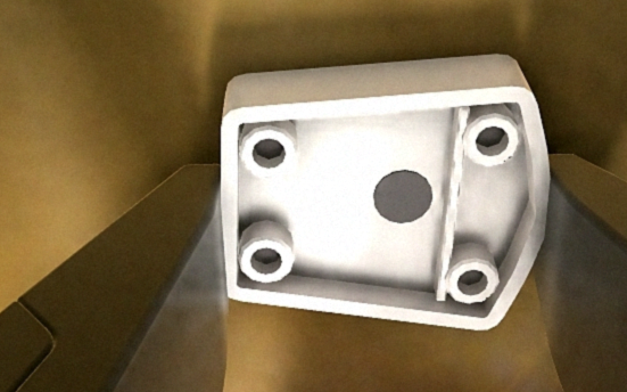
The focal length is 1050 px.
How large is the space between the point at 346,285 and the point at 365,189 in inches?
0.44

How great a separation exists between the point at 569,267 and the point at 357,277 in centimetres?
2.4

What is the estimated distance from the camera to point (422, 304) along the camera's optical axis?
0.109m

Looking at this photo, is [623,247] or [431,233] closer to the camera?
[623,247]

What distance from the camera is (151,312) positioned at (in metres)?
0.074

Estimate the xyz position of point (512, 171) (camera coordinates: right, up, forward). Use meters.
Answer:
(0.020, 0.002, 0.104)

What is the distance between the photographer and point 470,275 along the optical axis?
108 mm

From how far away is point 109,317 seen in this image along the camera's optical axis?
73mm

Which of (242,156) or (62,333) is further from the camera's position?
(242,156)

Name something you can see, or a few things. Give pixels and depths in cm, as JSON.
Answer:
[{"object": "white plastic plate", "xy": [404, 185], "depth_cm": 10.4}]

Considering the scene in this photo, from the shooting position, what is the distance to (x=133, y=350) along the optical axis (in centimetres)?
6.9

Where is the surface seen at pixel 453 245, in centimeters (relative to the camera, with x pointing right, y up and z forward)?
(1.4, -0.5, 10.8)

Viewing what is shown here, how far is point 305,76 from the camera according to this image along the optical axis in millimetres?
101

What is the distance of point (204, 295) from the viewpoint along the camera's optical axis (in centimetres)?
9.0

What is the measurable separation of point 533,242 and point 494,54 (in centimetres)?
1.9

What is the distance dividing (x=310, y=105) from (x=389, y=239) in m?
0.019

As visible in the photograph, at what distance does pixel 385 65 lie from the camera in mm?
102
